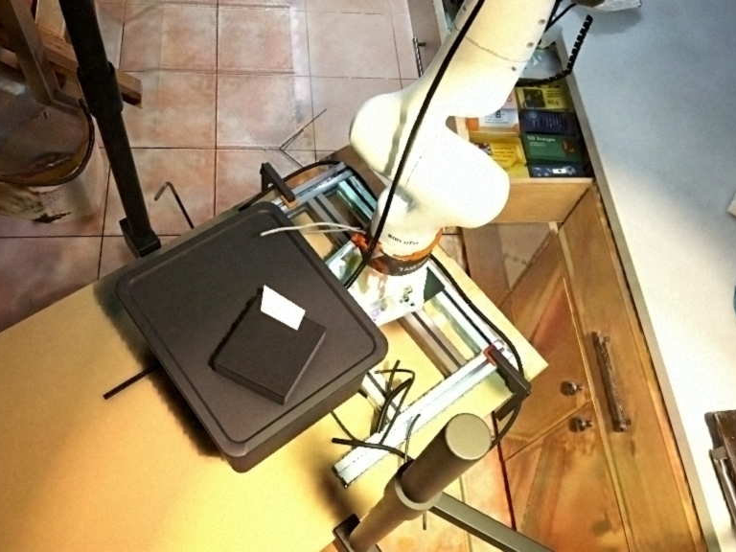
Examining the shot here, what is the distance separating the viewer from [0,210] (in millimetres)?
2099

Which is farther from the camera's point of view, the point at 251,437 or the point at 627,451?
the point at 627,451

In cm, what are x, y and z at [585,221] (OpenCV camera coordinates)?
(44.7, -11.2, 140.2)

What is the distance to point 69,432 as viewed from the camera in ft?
3.651

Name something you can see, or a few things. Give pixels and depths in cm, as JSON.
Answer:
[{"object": "flat black box", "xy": [274, 334], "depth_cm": 98.5}]

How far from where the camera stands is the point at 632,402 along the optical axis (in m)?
1.236

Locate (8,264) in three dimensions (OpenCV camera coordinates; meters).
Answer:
(-1.103, -0.037, 2.058)

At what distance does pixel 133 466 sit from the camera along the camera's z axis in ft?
3.617

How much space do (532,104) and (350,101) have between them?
1.104m

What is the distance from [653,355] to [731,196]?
39.6cm

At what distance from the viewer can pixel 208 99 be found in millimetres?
2454

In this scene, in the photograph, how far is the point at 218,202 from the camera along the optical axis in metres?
2.258

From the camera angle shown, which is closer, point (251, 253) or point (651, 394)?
point (251, 253)

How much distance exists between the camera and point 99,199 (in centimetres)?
217.6

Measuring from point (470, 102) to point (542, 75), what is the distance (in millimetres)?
799

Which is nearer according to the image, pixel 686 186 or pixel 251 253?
pixel 251 253

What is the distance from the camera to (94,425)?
3.686 ft

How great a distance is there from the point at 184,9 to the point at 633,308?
2.149 metres
